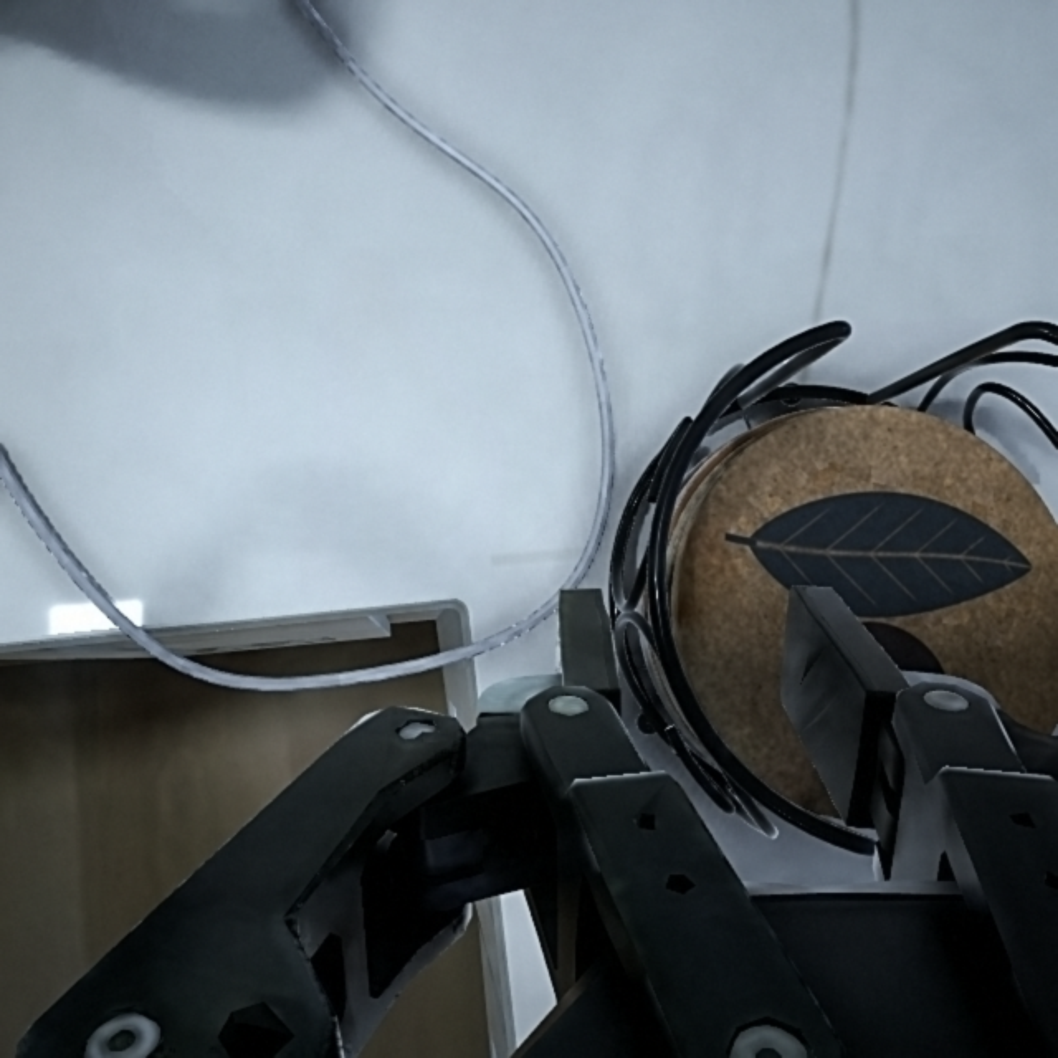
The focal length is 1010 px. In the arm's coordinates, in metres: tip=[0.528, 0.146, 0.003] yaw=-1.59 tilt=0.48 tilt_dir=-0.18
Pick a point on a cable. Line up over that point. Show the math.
Cable: pixel (609, 462)
Where the gripper would land: (664, 643)
Offset right in the picture ≈ 0.005 m (as if seen from straight overhead; perspective puts the point's pixel left of the landing spot)
Offset up in the picture ≈ 0.050 m
Picture right, in the arm's axes = (cos(yaw), sin(yaw)) = (cos(-1.59), sin(-1.59)) = (-0.019, -1.000)
Picture up, in the arm's axes = (-sin(yaw), cos(yaw)) = (1.000, -0.019)
Move = offset right × picture right + offset up × picture up = 0.005 × (-0.019, -1.000) + 0.050 × (1.000, -0.019) = (0.050, -0.006) m
Goal = tip + move = (0.528, 0.146) + (0.050, -0.006) = (0.578, 0.140) m
Length of the move = √(0.050² + (-0.006)²) = 0.050 m
Lined up to begin with (within 0.02 m)? 0.050 ≥ 0.02, so no
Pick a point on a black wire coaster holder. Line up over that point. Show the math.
Black wire coaster holder: pixel (723, 782)
Where the gripper would land: (664, 643)
Offset right in the picture ≈ 0.032 m
Offset up in the picture ≈ -0.034 m
Picture right, in the arm's axes = (cos(yaw), sin(yaw)) = (cos(-1.59), sin(-1.59)) = (-0.019, -1.000)
Picture up, in the arm's axes = (-sin(yaw), cos(yaw)) = (1.000, -0.019)
Move = offset right × picture right + offset up × picture up = 0.032 × (-0.019, -1.000) + (-0.034) × (1.000, -0.019) = (-0.035, -0.031) m
Goal = tip + move = (0.528, 0.146) + (-0.035, -0.031) = (0.493, 0.115) m
Length of the move = √((-0.035)² + (-0.031)²) = 0.047 m
Lined up to begin with (within 0.02 m)? 0.047 ≥ 0.02, so no
